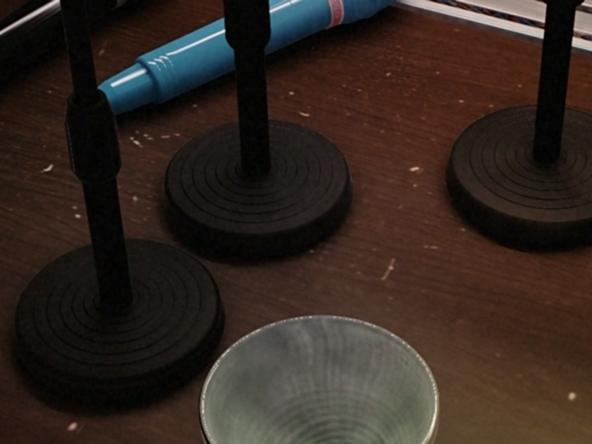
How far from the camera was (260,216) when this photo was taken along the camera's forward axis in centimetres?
85.2

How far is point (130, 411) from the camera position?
769 mm

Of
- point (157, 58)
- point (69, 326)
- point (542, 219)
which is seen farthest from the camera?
point (157, 58)

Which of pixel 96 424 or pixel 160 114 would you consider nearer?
pixel 96 424

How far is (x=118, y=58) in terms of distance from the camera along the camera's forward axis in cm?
99.9

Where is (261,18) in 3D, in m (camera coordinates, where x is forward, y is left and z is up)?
(0.800, 0.018, 0.107)

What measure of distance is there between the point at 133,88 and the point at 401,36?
0.623ft

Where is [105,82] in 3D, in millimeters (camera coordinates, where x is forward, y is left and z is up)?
(937, 117, 86)

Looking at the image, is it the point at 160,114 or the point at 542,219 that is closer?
the point at 542,219

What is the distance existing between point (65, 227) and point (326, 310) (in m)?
0.165

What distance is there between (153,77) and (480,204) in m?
0.224

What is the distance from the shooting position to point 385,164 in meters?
0.910

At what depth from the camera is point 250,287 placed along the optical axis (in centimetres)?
83.4

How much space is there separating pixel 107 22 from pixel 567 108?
1.050 ft

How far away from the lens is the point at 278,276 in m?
0.840

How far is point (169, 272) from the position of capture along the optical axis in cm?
81.9

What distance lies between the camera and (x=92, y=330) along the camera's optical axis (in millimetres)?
787

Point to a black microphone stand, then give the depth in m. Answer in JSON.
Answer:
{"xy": [297, 195], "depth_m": 0.864}
